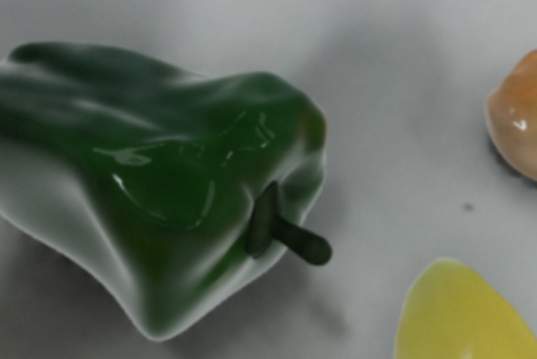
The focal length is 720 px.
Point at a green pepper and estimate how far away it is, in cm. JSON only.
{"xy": [103, 176], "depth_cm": 13.2}
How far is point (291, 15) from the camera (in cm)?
29.7
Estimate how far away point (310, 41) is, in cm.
28.3
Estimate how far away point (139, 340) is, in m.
0.177
